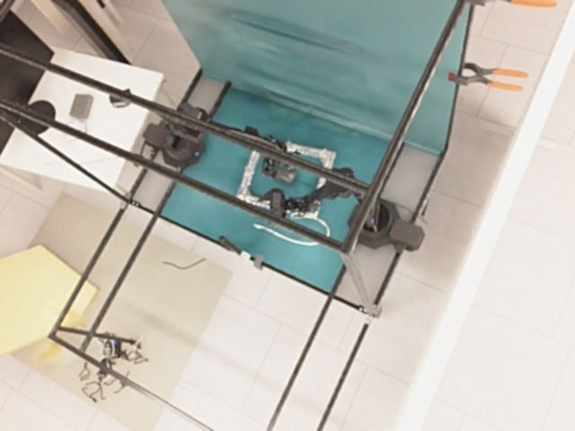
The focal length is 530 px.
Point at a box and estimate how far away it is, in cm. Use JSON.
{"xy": [82, 105], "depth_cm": 261.6}
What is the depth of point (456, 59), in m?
1.59
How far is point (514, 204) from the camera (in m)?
2.79
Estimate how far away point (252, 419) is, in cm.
271.9
